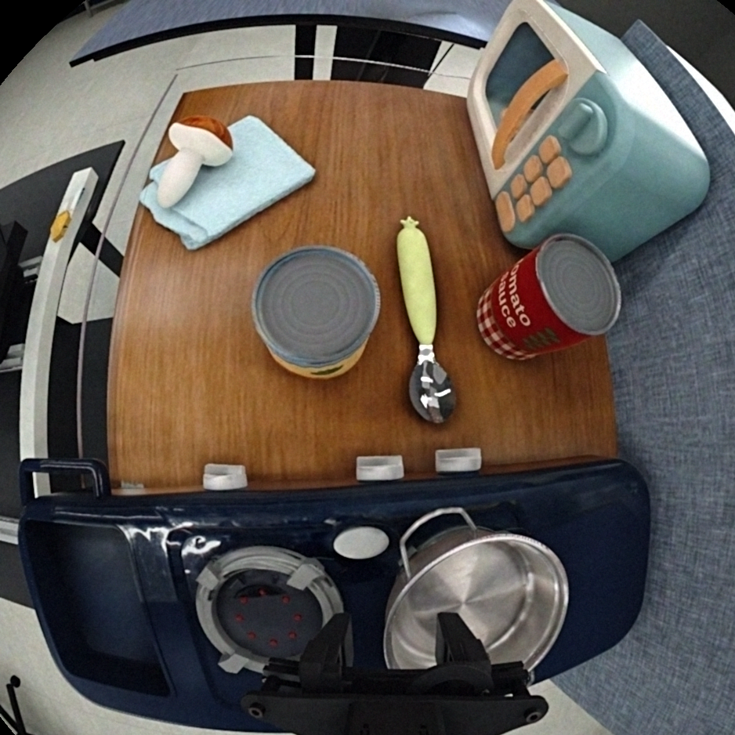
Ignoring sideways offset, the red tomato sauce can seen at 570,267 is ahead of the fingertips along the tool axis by 1.2 cm.
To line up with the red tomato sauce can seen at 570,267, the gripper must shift right.
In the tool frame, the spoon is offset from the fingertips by 1.6 cm to the right, 18.5 cm up and 5.9 cm forward.
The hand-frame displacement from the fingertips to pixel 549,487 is 9.5 cm to the right, 6.4 cm up and 4.8 cm forward.
